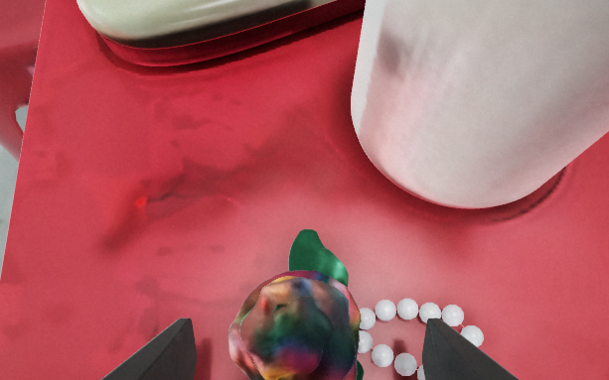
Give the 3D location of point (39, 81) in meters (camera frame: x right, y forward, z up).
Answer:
(-0.111, 0.180, 0.045)

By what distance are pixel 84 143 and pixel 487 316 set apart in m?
0.16

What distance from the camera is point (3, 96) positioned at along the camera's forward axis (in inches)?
23.91

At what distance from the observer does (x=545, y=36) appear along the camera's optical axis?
7.7cm

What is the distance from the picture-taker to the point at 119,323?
5.57 inches

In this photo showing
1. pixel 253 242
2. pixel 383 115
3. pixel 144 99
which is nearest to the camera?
pixel 383 115

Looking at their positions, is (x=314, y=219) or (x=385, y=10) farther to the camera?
(x=314, y=219)

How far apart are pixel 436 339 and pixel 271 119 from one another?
107mm

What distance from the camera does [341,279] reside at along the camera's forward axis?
13.1 cm

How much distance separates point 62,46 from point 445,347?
193mm

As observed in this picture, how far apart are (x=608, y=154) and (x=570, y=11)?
11.9 cm

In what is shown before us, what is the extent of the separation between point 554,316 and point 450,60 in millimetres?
99

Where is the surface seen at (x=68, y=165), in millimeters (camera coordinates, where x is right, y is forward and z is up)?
(-91, 165, 10)

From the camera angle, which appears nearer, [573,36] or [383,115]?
[573,36]

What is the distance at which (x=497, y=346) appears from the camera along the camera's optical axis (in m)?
0.14

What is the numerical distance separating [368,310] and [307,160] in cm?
6.0

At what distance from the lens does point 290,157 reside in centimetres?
16.5

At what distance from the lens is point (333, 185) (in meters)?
0.16

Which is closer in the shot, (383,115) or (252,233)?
(383,115)

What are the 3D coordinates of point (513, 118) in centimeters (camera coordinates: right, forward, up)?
(4.9, 9.9, 1.7)

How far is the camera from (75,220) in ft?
0.51

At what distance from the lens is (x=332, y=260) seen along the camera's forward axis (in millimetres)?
133

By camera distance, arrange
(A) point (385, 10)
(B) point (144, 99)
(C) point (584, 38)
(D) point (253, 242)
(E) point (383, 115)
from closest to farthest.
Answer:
(C) point (584, 38), (A) point (385, 10), (E) point (383, 115), (D) point (253, 242), (B) point (144, 99)
